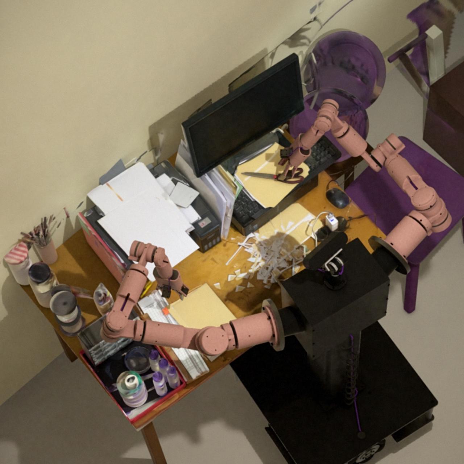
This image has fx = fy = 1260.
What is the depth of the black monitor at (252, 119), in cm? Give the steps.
Real span: about 47.8 cm
Edges: (189, 159), (302, 88)
Apparent span = sqrt((302 - 189)^2 + (159 - 88)^2) = 133 px
Distance = focal length * real span / apparent span = 1260 * 47.8 / 133 = 452.8 cm
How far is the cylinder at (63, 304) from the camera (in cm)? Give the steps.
Real span: about 12.9 cm
Edges: (58, 292), (72, 325)
Apparent span = sqrt((72 - 58)^2 + (325 - 292)^2) = 36 px
Distance = focal length * real span / apparent span = 1260 * 12.9 / 36 = 451.5 cm
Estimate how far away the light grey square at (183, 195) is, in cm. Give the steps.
Real span: about 8.2 cm
Edges: (172, 190), (193, 200)
Apparent span = sqrt((193 - 172)^2 + (200 - 190)^2) = 23 px
Distance = focal length * real span / apparent span = 1260 * 8.2 / 23 = 449.2 cm
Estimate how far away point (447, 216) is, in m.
4.08
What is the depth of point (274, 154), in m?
4.52
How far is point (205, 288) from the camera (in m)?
4.43
